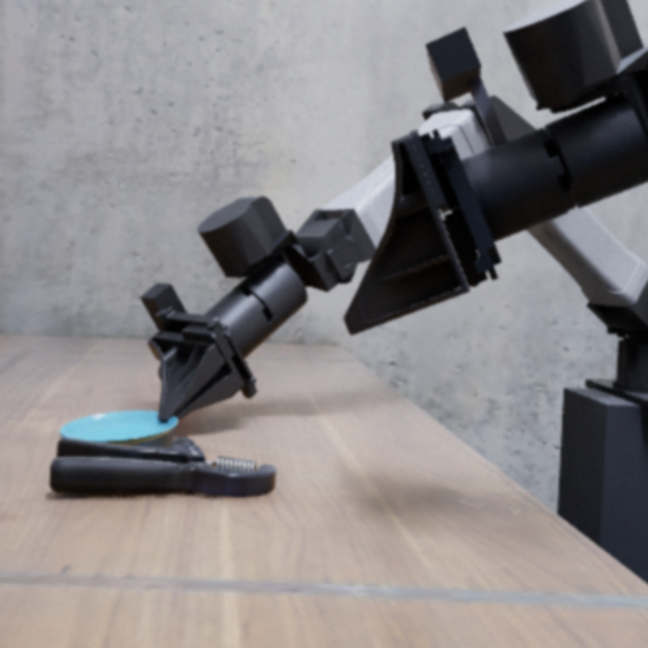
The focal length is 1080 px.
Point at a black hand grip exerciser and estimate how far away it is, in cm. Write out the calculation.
Location: (162, 468)
Edges: (50, 465), (276, 468)
Size in pixels = sqrt((276 - 50)^2 + (468 - 465)^2) = 226 px
Physical size: about 15.9 cm
Depth = focal length * physical size / size in pixels = 1080 * 15.9 / 226 = 76.0 cm
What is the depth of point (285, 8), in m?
1.77
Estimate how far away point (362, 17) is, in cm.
177.1
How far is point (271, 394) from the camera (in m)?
1.21
